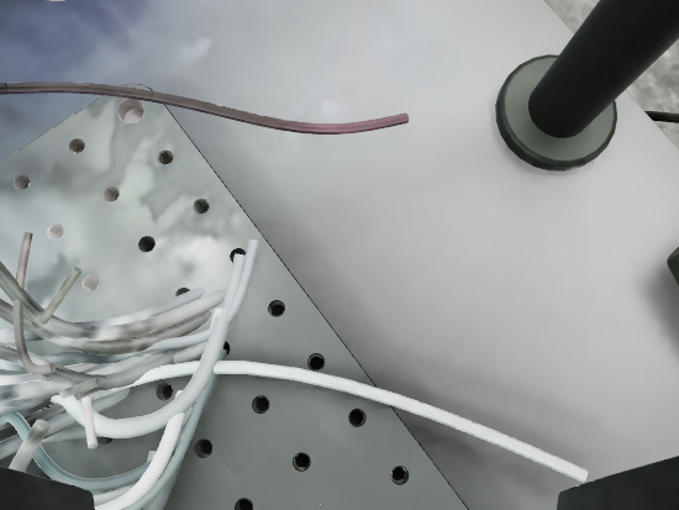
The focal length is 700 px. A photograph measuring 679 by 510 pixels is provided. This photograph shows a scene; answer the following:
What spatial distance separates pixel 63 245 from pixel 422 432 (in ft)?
0.516

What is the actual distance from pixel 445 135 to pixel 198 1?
0.127 meters

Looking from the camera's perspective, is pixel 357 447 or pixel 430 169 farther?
pixel 430 169

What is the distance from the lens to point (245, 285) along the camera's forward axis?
0.878 feet

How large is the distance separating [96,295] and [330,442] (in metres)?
0.104

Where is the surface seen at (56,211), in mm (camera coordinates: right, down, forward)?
(-111, -17, 276)

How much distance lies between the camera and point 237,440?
259mm

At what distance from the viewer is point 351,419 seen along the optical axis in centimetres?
27.0

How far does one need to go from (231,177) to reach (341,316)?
0.075 m

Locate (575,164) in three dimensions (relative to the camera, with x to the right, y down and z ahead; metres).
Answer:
(0.099, -0.038, 0.292)

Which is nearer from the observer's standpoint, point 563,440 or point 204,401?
point 204,401

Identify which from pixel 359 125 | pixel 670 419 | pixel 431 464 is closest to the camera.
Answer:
pixel 359 125

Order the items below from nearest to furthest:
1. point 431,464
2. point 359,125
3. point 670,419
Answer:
point 359,125, point 431,464, point 670,419

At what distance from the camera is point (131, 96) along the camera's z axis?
23.4 centimetres

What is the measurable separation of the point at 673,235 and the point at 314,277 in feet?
0.500

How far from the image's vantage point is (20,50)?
0.307 m

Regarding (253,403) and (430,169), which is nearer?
(253,403)

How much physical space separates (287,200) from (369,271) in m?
0.046

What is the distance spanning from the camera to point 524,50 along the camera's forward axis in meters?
0.311

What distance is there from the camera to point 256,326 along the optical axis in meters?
0.268

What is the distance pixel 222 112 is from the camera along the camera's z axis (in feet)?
0.769

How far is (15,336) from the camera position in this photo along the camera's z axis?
23.5cm

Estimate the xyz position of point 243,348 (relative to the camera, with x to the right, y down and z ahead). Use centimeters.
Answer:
(-3.6, 3.5, 26.6)
